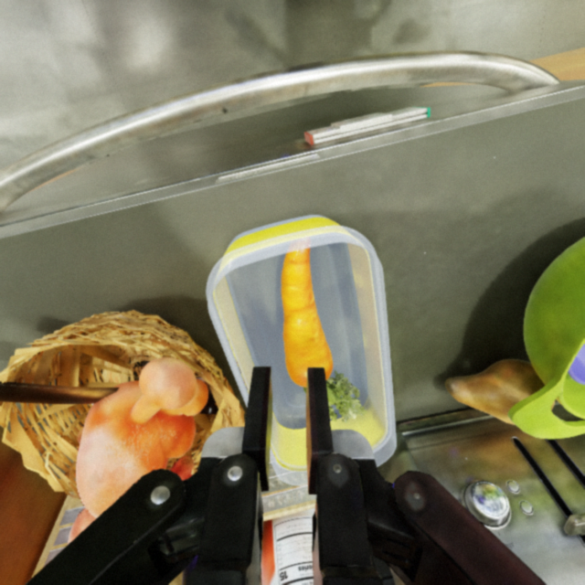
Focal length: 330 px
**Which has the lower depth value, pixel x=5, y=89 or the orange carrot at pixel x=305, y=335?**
the orange carrot at pixel x=305, y=335

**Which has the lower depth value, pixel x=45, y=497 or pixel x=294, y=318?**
pixel x=294, y=318

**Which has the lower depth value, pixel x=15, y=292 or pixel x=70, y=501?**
pixel x=15, y=292

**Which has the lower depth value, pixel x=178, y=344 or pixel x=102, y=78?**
pixel x=178, y=344

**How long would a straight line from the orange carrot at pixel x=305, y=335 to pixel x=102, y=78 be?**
100.1 centimeters

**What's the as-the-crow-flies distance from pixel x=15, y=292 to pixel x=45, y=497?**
23.6 centimeters

